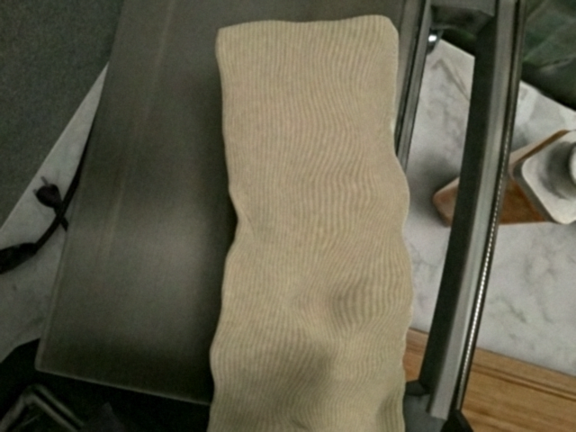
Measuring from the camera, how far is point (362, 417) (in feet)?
0.580

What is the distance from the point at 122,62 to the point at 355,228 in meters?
0.179

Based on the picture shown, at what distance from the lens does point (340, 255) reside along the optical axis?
14.9 cm

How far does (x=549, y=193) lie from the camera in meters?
0.247

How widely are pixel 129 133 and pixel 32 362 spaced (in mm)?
173

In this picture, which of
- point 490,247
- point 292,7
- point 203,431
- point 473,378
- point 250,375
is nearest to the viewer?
point 250,375

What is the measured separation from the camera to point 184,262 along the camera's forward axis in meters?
0.201

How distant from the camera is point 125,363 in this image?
0.197 meters

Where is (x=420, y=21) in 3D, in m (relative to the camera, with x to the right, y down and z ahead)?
(0.084, -0.123, 0.212)

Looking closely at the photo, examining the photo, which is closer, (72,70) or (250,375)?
(250,375)

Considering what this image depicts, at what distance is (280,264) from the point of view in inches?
5.74

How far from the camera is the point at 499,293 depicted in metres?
0.411

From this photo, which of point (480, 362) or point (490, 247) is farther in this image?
point (480, 362)

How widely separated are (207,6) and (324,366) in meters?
0.220

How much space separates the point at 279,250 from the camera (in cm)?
14.5

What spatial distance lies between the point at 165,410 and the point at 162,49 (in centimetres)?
26.1

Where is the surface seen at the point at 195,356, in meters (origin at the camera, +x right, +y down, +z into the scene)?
(-0.054, 0.083, 0.198)
